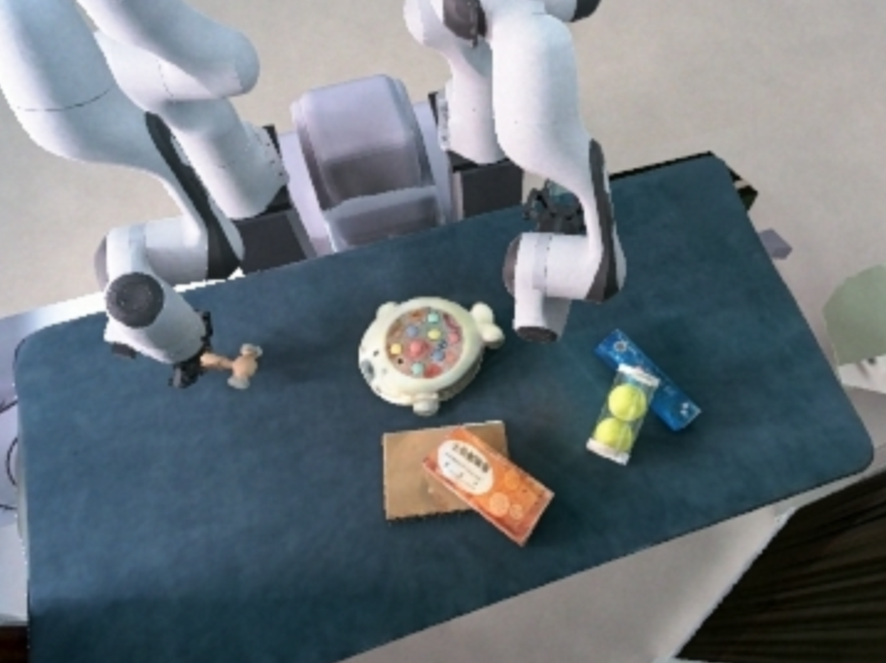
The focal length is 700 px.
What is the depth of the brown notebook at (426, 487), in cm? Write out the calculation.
True span ≈ 14.9 cm
Endpoints: (419, 430), (431, 519)
Span in pixels = √((431 - 419)² + (519 - 430)²) = 90 px
Distance = focal length × true span / span in pixels = 700 × 14.9 / 90 = 115.9 cm
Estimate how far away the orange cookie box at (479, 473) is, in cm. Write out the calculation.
True span ≈ 19.8 cm
Endpoints: (441, 443), (536, 519)
Span in pixels = √((536 - 441)² + (519 - 443)²) = 122 px
Distance = focal length × true span / span in pixels = 700 × 19.8 / 122 = 113.6 cm
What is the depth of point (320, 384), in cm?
124.4
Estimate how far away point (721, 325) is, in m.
1.341
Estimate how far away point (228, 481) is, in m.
1.163
